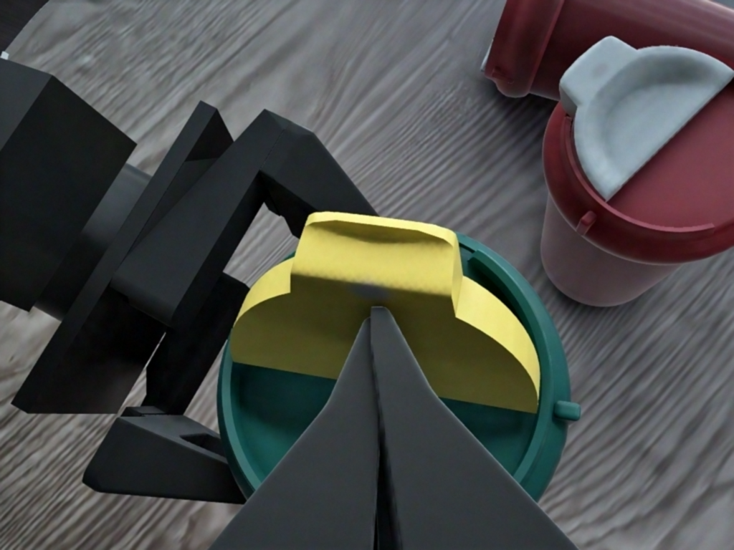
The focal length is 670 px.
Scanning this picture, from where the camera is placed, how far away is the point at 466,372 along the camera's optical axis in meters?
0.137

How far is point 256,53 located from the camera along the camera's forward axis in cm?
44.2

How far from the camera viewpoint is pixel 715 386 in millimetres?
346

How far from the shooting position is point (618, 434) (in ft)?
1.137

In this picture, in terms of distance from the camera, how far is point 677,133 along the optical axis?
248mm

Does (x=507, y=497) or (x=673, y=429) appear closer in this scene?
(x=507, y=497)

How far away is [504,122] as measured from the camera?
40.4 cm

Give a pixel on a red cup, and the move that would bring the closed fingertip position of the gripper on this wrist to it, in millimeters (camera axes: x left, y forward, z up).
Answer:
(634, 167), offset (-94, 111, 51)

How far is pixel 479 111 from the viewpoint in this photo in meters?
0.408

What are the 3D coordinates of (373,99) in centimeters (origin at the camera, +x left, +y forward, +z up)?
(-0.4, 42.1, 11.0)

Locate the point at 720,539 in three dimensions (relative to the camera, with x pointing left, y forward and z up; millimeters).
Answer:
(-173, 327, -129)

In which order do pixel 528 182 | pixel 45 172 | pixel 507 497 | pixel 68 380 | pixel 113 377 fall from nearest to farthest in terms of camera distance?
pixel 507 497, pixel 45 172, pixel 68 380, pixel 113 377, pixel 528 182

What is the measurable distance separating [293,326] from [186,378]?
106mm

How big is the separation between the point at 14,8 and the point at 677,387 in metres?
1.435

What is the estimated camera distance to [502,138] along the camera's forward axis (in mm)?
401

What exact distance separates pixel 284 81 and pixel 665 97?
9.99 inches

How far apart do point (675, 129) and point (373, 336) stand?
184 mm
